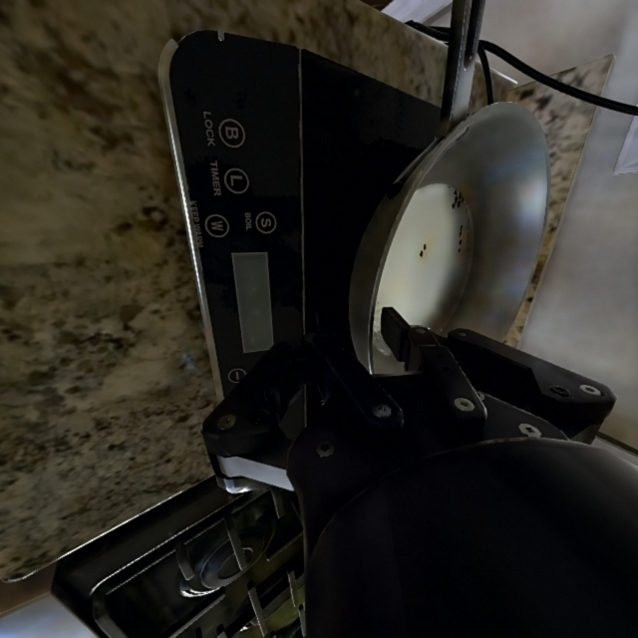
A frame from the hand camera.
In the plane normal to the approach direction, the tool must move to align with pixel 326,182 by 1.8 cm left and 9.0 cm up.
The end effector points straight at pixel 53,84 after shifting 16.5 cm left and 13.4 cm up.
The depth of pixel 326,182 is 16.6 cm.
